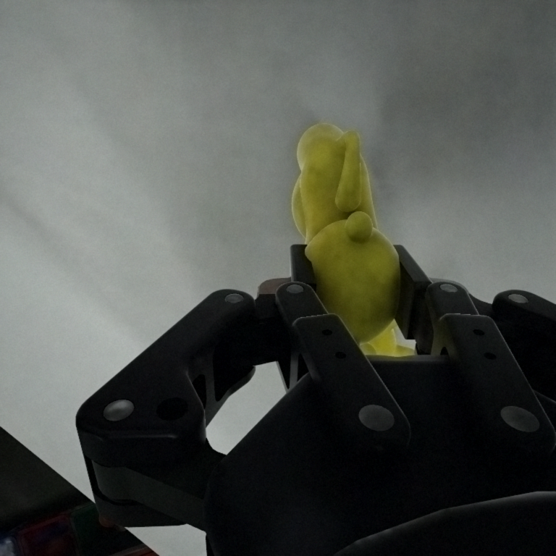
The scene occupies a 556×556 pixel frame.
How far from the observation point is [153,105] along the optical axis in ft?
0.711

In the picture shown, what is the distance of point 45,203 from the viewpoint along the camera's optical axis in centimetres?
24.0

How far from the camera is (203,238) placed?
0.254 metres

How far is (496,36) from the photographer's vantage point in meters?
0.207

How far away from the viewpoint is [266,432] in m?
0.076

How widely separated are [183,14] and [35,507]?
162.7cm

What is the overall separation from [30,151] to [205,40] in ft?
0.374

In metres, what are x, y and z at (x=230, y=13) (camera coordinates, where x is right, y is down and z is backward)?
(-0.023, -0.128, -0.198)

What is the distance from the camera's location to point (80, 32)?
0.200m

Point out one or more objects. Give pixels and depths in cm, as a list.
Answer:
- yellow animal toy (357, 245): 14.0 cm

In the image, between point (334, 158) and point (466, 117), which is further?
point (466, 117)

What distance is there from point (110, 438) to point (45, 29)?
0.696 feet

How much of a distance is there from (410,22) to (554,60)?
0.079 metres

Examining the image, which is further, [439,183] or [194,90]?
[439,183]

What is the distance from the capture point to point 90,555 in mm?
1196

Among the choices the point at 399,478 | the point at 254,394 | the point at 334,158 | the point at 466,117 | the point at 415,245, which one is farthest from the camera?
the point at 254,394

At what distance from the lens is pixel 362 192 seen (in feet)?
0.533

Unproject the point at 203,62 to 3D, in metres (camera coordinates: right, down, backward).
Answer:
(-0.038, -0.109, -0.208)
